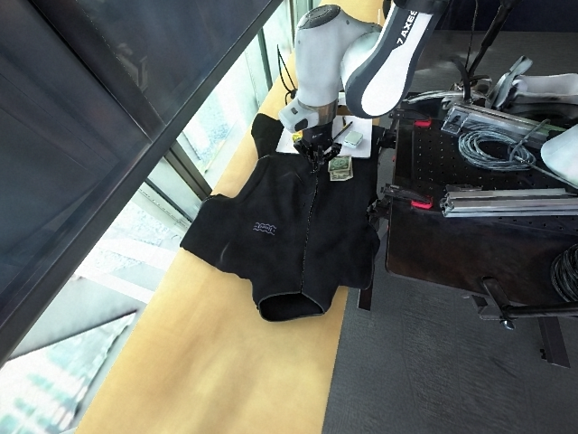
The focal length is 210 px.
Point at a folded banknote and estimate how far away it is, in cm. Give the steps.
Position in the image: (338, 166)
Edge pixels: (327, 169), (352, 167)
Size in pixels = sqrt((352 - 327)^2 + (169 - 167)^2) = 25 px
True size: about 7.1 cm
Depth = focal length * true size / size in pixels = 210 * 7.1 / 25 = 59.6 cm
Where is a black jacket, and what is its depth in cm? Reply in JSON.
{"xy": [296, 254], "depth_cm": 51.2}
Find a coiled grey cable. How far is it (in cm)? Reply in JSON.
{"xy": [488, 160], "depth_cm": 47.7}
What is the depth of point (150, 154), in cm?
49.2
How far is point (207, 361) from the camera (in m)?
0.456
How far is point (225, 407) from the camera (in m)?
0.415
